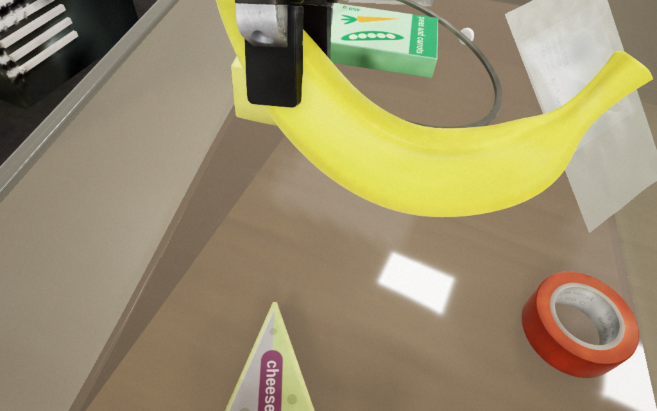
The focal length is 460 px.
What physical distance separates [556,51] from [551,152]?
0.26m

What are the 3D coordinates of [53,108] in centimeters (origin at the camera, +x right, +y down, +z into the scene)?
(-95.5, -33.8, 159.3)

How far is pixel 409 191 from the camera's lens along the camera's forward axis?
0.18 metres

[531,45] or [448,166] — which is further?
[531,45]

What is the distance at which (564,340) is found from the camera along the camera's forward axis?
223mm

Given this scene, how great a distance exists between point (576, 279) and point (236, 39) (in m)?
0.21

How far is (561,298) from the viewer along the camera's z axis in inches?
9.91

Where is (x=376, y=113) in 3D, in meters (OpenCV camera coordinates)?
(0.020, -0.038, 0.190)

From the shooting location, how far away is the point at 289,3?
0.17 metres

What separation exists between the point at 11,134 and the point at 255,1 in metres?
1.69

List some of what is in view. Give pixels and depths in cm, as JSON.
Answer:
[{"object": "yellow banana", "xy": [319, 124], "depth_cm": 18.5}, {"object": "green vegetable box", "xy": [397, 46], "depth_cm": 37.5}, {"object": "dark grey ring", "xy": [466, 34], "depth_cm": 41.3}]

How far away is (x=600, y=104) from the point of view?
16.7 cm

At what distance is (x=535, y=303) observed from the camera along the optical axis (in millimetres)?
235

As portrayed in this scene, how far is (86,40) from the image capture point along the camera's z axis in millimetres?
1704

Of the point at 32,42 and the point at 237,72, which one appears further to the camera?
the point at 32,42

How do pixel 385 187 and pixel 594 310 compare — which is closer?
pixel 385 187

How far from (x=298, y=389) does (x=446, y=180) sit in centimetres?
11.1

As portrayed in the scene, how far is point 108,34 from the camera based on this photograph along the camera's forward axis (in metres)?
1.79
